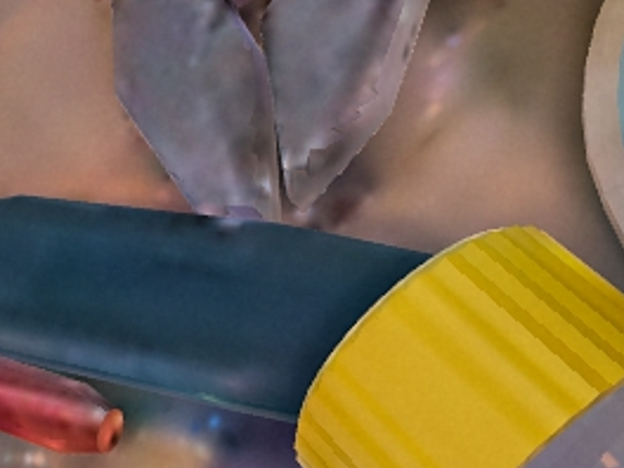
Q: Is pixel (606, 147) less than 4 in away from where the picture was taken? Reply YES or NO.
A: NO
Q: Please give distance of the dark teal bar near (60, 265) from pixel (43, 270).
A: 0.1 in
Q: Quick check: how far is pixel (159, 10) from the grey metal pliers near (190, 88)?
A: 0.6 in
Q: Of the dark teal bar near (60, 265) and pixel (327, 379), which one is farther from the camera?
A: the dark teal bar near (60, 265)
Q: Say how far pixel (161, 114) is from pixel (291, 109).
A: 0.9 in
